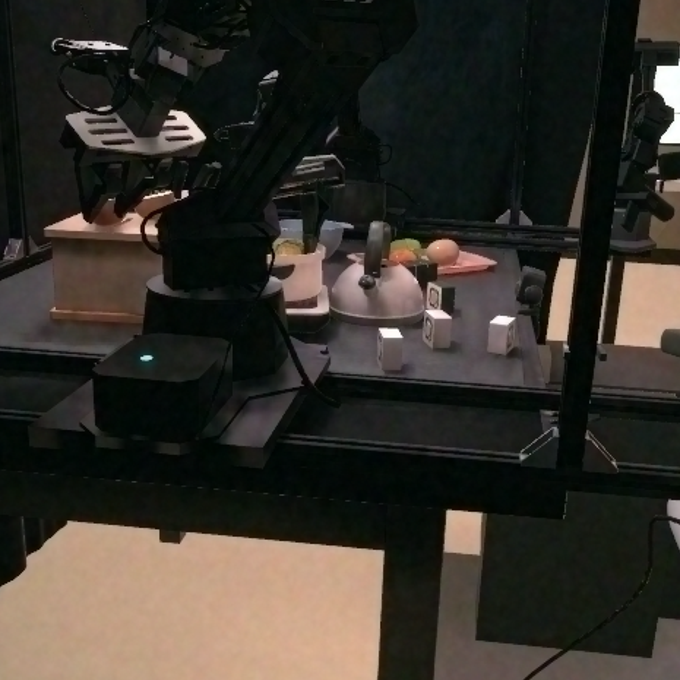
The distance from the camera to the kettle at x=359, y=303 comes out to 110.2 cm.
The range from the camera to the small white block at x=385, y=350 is 93.5 cm.
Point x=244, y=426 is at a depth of 70.1 cm.
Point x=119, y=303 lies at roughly 108.6 cm from the camera.
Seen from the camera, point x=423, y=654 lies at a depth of 76.9 cm.
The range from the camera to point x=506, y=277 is 141.4 cm.
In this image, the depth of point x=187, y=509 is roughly 77.7 cm.
